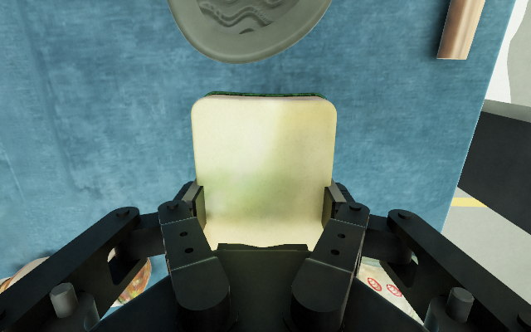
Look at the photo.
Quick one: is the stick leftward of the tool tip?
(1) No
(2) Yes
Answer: (1) No
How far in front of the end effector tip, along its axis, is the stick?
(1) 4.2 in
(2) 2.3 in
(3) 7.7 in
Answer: (1) 4.2 in
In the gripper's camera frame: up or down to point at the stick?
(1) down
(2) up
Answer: (2) up
